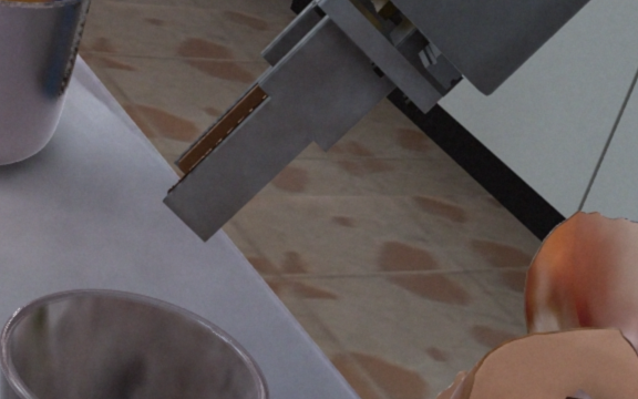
Q: In this picture, how far from the camera is the spot at pixel column 251, row 207?
A: The camera is 240 cm from the spot at pixel column 251, row 207.
Q: what is distance of the spot at pixel column 398, row 39 to the camera
A: That's 40 cm.
Q: How far away does the spot at pixel column 407, row 348 sit from the point where this was shot?
A: It's roughly 218 cm from the lens.
Q: What's the depth to the spot at pixel column 628, row 162?
A: 233 cm from the camera.
Q: Next, the distance between the spot at pixel column 276, row 78 and the spot at pixel column 398, row 39.
A: roughly 3 cm
